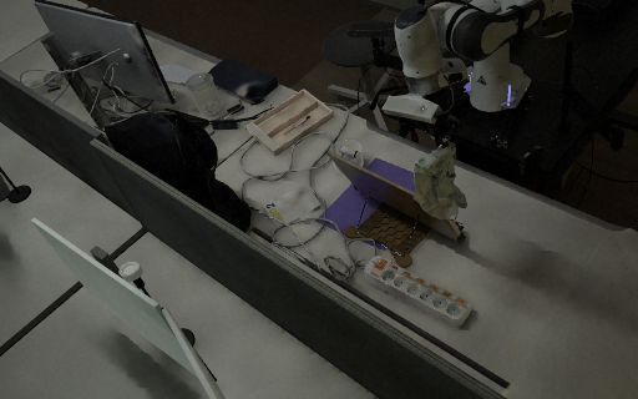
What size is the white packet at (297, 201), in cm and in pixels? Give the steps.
Actual span ~ 15.8 cm
Opposite edges: (271, 215), (314, 194)
Apparent span = sqrt((314 - 271)**2 + (215 - 194)**2) = 48 px
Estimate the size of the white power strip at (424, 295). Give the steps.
Actual span ~ 34.5 cm
Opposite edges: (361, 262), (467, 317)
Apparent span = sqrt((467 - 361)**2 + (317 - 262)**2) = 119 px
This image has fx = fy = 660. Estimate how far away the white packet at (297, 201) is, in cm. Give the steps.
Distance = focal length * actual span / apparent span = 660 * 15.8 / 48 = 217.2 cm
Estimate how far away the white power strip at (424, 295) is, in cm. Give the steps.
Distance = focal length * actual span / apparent span = 660 * 34.5 / 119 = 191.3 cm
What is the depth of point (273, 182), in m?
2.28
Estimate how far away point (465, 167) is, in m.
2.14
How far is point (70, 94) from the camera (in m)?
2.96
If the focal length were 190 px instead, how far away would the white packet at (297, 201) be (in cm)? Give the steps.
Distance = focal length * actual span / apparent span = 190 * 15.8 / 48 = 62.5 cm
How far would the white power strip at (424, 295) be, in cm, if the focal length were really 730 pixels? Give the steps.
Distance = focal length * actual span / apparent span = 730 * 34.5 / 119 = 211.6 cm
